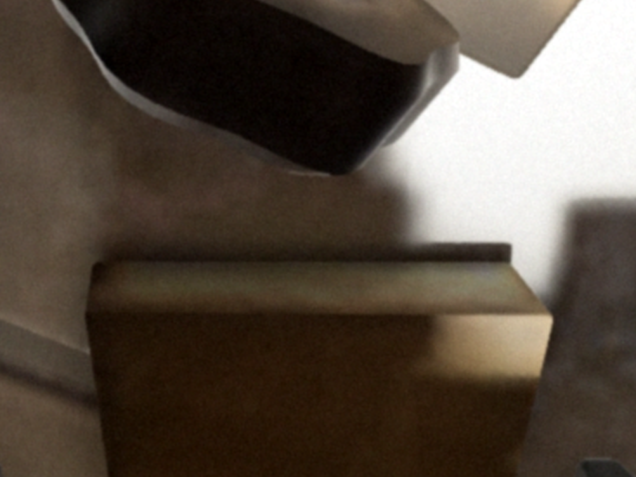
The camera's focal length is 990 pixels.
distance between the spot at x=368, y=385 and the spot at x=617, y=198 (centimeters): 3.4
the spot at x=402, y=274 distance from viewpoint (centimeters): 10.7
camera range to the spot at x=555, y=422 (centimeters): 12.4
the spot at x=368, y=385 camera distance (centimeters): 10.4
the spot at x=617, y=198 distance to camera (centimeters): 10.8
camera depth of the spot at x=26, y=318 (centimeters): 11.6
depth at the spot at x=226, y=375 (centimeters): 10.3
